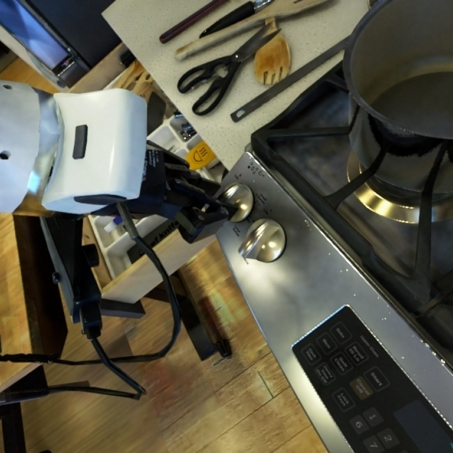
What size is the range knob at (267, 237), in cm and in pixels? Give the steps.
Actual span: about 5.3 cm
Endpoints: (256, 260), (276, 221)
Span in pixels = sqrt((276 - 256)^2 + (260 - 221)^2) = 44 px
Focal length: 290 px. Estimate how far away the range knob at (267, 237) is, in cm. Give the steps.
Depth = focal length * actual span / span in pixels = 290 * 5.3 / 44 = 34.9 cm
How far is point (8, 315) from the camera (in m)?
0.524
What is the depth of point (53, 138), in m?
0.176
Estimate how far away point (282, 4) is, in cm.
48.9
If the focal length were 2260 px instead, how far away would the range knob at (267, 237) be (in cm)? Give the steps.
Depth = focal length * actual span / span in pixels = 2260 * 5.3 / 44 = 272.2 cm
